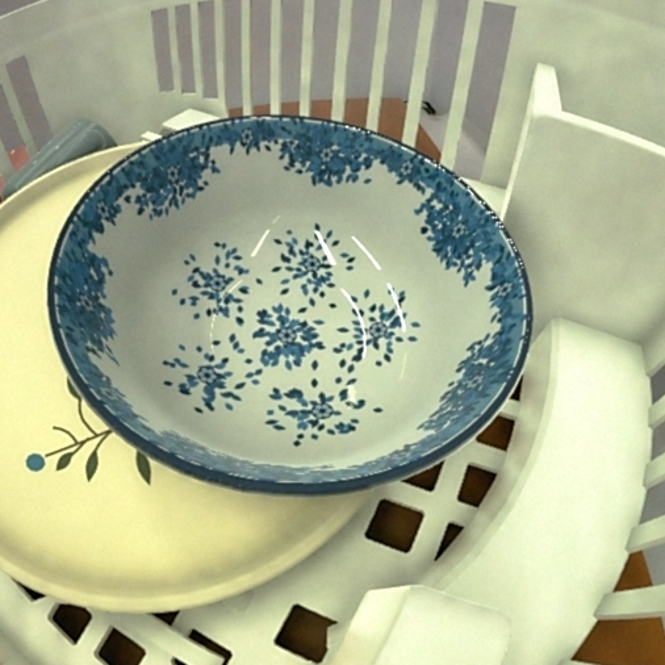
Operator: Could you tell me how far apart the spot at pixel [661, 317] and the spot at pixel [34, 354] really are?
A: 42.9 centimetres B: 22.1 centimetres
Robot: B: 22.1 centimetres
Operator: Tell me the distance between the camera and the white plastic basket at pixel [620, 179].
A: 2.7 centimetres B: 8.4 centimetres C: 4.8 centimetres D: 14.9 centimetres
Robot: B: 8.4 centimetres
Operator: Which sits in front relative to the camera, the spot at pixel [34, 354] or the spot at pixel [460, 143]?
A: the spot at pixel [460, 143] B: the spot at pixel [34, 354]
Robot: B: the spot at pixel [34, 354]
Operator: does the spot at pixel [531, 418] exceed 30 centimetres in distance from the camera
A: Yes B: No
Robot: B: No
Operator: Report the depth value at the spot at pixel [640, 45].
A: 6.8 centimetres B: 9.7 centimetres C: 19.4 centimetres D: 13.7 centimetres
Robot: B: 9.7 centimetres
